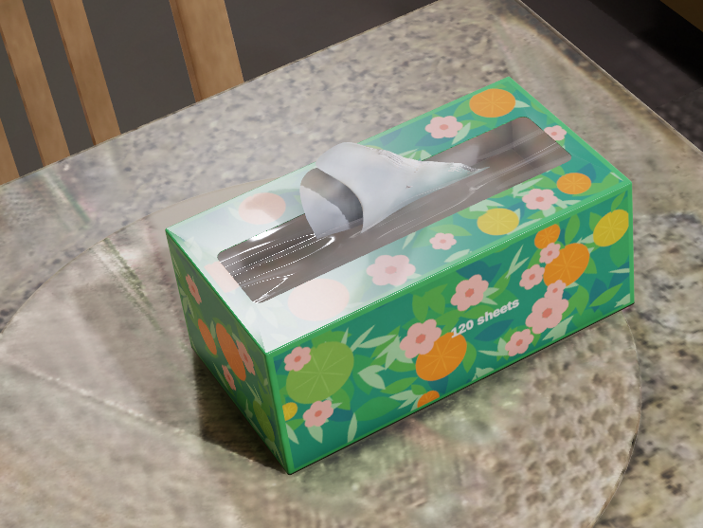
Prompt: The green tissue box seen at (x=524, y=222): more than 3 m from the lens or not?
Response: No

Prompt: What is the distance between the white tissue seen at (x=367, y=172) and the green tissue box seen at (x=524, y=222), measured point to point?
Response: 0.088 m

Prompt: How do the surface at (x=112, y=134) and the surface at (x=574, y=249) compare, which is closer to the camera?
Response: The surface at (x=574, y=249)

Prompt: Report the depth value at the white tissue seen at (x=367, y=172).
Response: 1.030 m

